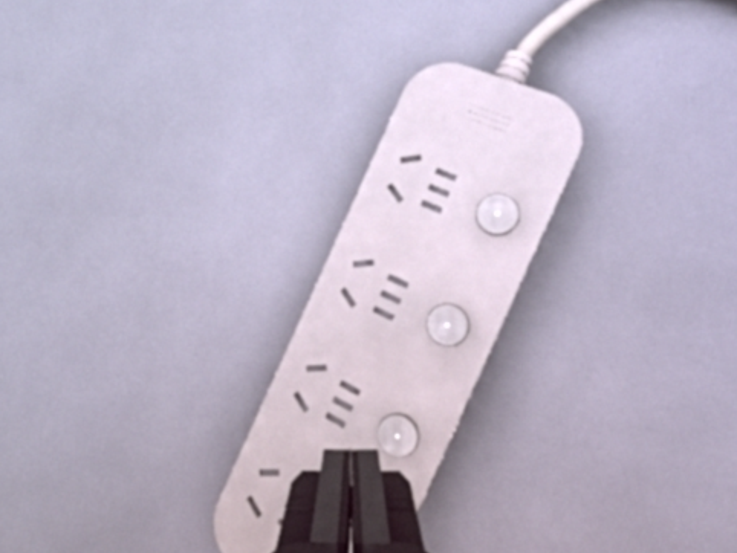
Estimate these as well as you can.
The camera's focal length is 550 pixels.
Along where the gripper points, the separation between its tips and the white power strip at (439,211) is 7.5 centimeters.
The gap from the gripper tips to the white power cord at (574,9) is around 18.7 centimeters.
In the plane normal to the approach direction, the tool must move to align with the white power strip at (439,211) by 3.2 centimeters right and 6.3 centimeters up.
With respect to the fingers, the spot at pixel (92,229) is located on the left.
In the eye-in-hand camera, the up/down gap between the gripper's aim and the spot at pixel (92,229) is 4.9 centimeters up.
Counting only the direction the gripper points, the spot at pixel (92,229) is ahead of the jaw tips by 14.4 centimeters.
